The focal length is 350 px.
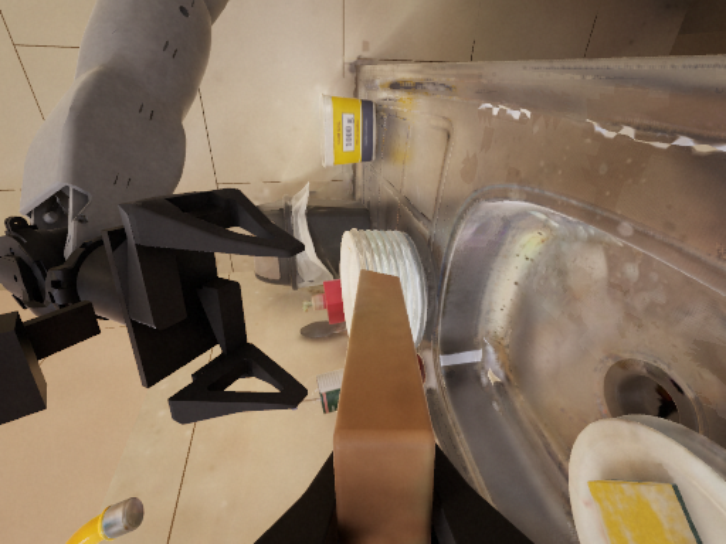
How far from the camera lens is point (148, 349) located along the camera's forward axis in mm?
212

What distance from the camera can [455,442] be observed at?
19.05 inches

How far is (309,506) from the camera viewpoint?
68 millimetres

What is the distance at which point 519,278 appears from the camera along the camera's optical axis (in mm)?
458

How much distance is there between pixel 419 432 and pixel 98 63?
1.285 feet

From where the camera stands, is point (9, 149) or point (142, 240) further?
point (9, 149)

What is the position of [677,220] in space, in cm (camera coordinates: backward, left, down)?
(-18.5, -16.9, -2.8)

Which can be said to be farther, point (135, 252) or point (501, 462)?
point (501, 462)

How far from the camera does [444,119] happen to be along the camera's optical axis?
0.44m

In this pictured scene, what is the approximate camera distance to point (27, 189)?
27.7cm

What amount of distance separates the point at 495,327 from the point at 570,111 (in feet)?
1.09

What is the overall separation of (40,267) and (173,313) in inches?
4.71

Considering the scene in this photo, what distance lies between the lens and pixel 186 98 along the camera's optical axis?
353 mm

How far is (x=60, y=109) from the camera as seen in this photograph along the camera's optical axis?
0.894 ft

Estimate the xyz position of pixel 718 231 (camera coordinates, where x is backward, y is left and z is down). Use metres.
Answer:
(-0.168, -0.173, -0.020)

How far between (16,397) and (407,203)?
1.737 feet

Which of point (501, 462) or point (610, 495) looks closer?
point (610, 495)
